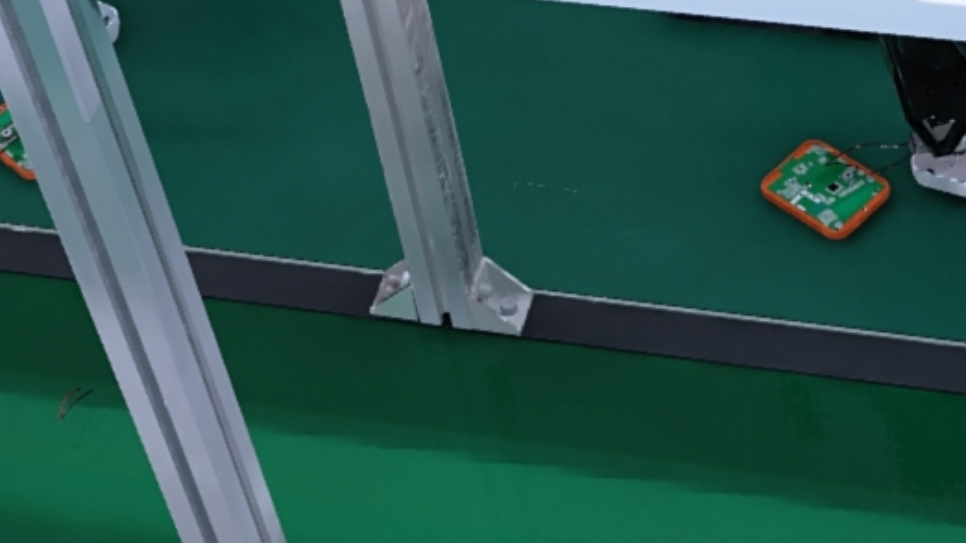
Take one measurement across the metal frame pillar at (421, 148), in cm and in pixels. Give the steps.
Physical size ≈ 5.5 cm
Edges: (380, 159), (458, 139)
Apparent size = sqrt((458 - 380)^2 + (159 - 139)^2) = 81 px
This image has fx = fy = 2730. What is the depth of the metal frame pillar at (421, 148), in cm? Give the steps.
Distance from the camera = focal length * physical size / apparent size = 2730 * 5.5 / 81 = 185.4 cm
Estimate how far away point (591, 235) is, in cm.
194.5
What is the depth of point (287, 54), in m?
2.091
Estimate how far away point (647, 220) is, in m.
1.949
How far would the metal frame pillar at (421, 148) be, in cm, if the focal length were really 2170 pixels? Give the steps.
Distance from the camera = focal length * physical size / apparent size = 2170 * 5.5 / 81 = 147.3 cm
